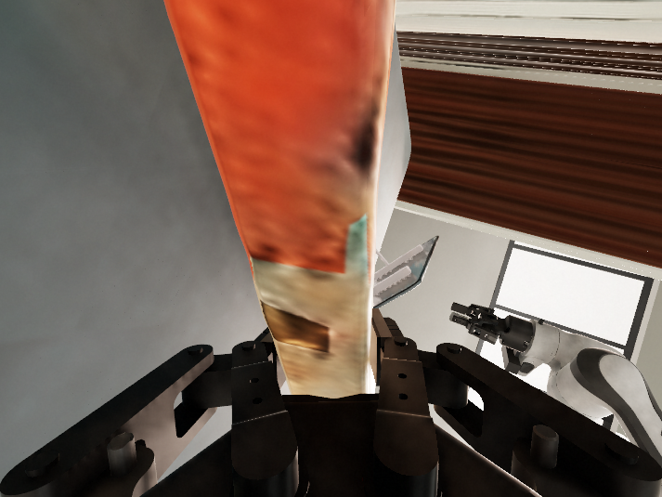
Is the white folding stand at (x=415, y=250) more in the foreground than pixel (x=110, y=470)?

no

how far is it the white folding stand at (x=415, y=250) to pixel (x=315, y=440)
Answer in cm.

approximately 52.7cm

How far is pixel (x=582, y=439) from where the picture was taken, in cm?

approximately 6.4cm

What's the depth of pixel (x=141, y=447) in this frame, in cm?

approximately 7.3cm

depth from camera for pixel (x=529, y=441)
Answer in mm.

approximately 73mm

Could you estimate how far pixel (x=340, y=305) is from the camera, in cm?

approximately 8.8cm

